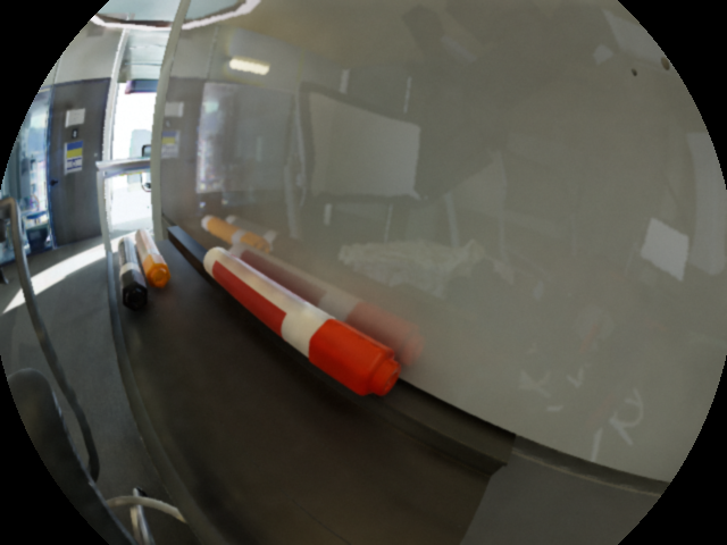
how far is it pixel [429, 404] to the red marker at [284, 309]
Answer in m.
0.060 metres

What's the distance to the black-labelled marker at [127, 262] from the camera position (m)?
0.117 metres

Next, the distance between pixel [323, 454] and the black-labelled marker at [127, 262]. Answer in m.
0.162 metres

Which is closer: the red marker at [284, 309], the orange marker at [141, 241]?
The red marker

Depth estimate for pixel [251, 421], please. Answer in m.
0.070 metres

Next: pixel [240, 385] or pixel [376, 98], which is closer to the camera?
Pixel [376, 98]

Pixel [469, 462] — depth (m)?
0.062 metres

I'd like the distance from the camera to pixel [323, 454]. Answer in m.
0.065 metres

